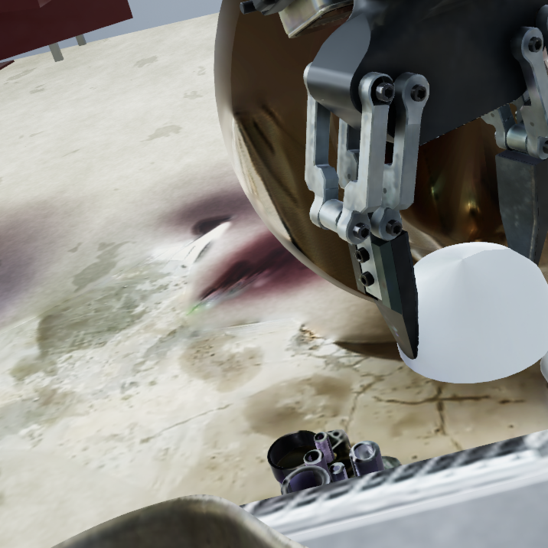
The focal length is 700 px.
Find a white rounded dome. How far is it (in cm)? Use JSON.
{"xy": [468, 320], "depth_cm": 26.0}
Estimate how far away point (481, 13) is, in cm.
22.8
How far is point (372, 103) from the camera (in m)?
0.206
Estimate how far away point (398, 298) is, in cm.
25.0
